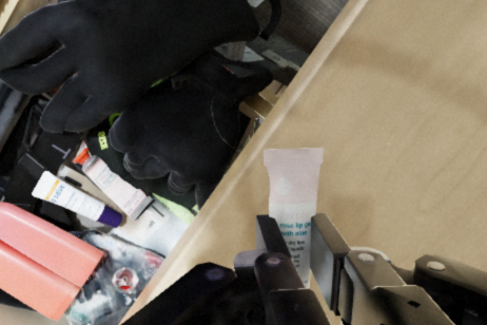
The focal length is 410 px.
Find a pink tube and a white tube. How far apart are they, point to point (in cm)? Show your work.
Pink tube: at (118, 186), depth ≈ 38.9 cm
White tube: at (45, 191), depth ≈ 37.1 cm
Gap across the image ≈ 6.2 cm
Depth gap = 38.9 - 37.1 = 1.8 cm
Distance = sqrt(gap across the image^2 + depth gap^2) = sqrt(6.2^2 + 1.8^2) = 6.5 cm
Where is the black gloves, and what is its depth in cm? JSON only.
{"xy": [100, 36], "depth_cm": 27.4}
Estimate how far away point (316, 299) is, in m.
0.096
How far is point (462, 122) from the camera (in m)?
0.201
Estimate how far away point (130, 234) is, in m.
0.419
